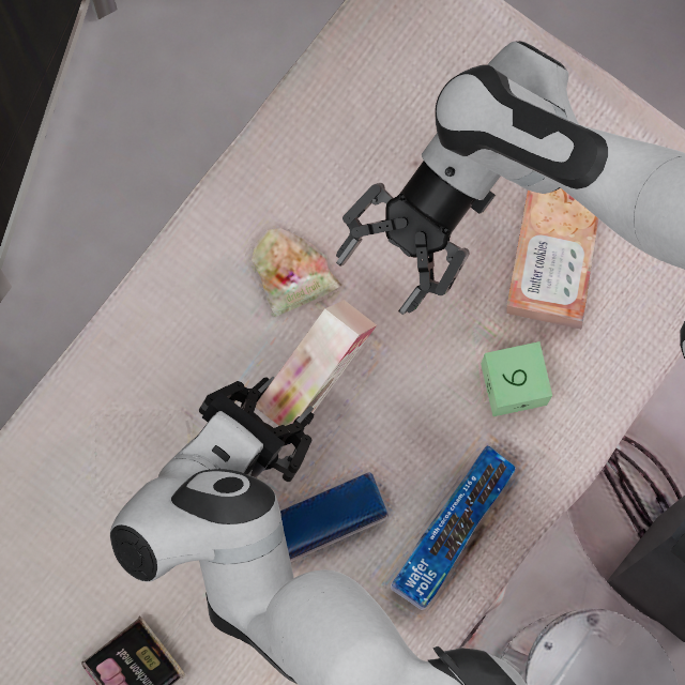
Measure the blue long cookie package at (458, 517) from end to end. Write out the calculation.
True size ≈ 21.0 cm
Edge pixels: (406, 599), (499, 454)
Size in the image = √((499 - 406)² + (599 - 454)²) = 172 px
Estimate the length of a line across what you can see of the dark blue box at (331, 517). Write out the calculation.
True size ≈ 6.1 cm
Edge pixels: (321, 493), (341, 539)
Size in the image = √((341 - 321)² + (539 - 493)²) = 50 px
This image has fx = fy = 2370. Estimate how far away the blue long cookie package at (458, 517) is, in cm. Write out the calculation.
Distance from the camera = focal length × true size / size in the image = 2370 × 21.0 / 172 = 289.4 cm
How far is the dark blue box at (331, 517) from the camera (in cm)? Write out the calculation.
Distance from the camera = focal length × true size / size in the image = 2370 × 6.1 / 50 = 289.1 cm
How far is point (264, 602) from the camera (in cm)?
251.9
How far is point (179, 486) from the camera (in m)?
2.548
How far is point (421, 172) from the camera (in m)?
2.691
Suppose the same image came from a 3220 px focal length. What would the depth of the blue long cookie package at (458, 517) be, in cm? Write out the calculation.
Distance from the camera = focal length × true size / size in the image = 3220 × 21.0 / 172 = 393.1 cm
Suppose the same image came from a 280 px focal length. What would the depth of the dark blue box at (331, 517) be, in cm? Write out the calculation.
Distance from the camera = focal length × true size / size in the image = 280 × 6.1 / 50 = 34.2 cm
